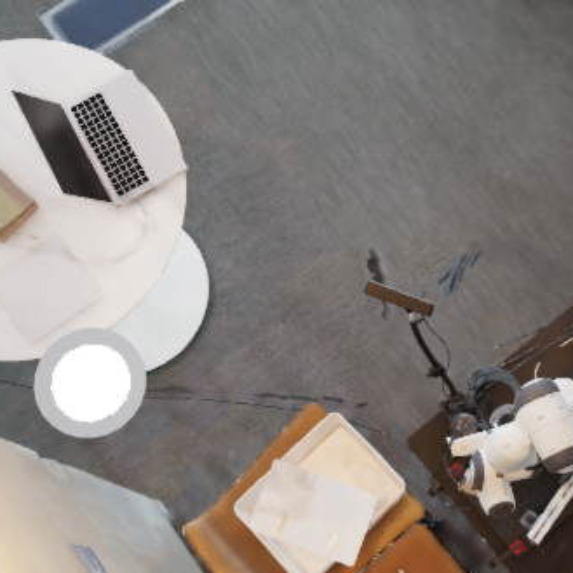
- In this image, is the white board lid near 331,507 narrower than 8 centimeters? (yes/no)
- No
- What would the white board lid near 331,507 measure tip to tip?
- About 29 centimeters
- How much distance lies between the laptop near 75,147 and the white board lid near 331,507, point to point?
- About 116 centimeters
